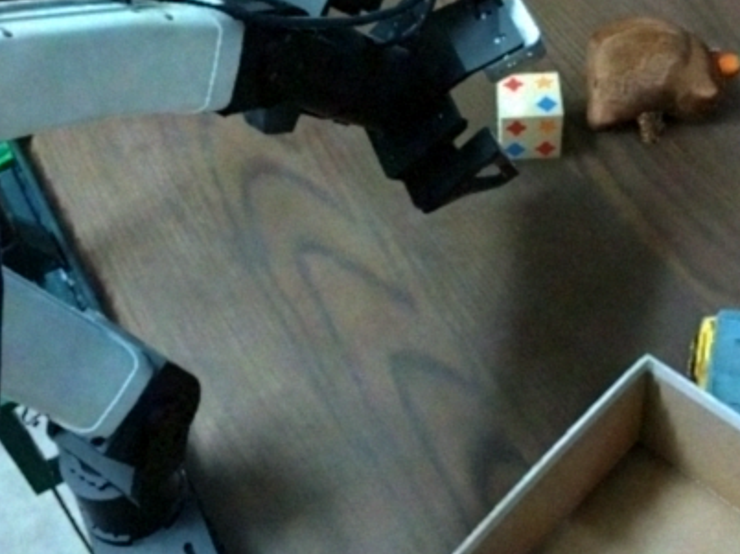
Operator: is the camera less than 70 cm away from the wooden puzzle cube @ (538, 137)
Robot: no
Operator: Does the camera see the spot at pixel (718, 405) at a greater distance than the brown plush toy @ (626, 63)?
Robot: no
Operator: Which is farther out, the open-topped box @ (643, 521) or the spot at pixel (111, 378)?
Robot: open-topped box @ (643, 521)
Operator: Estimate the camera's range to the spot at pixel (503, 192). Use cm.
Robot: 95.9
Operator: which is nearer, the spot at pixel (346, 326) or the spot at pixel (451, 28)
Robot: spot at pixel (451, 28)
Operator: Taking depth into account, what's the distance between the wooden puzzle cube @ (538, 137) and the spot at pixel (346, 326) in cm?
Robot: 22.4
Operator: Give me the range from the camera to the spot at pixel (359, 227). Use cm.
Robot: 95.1
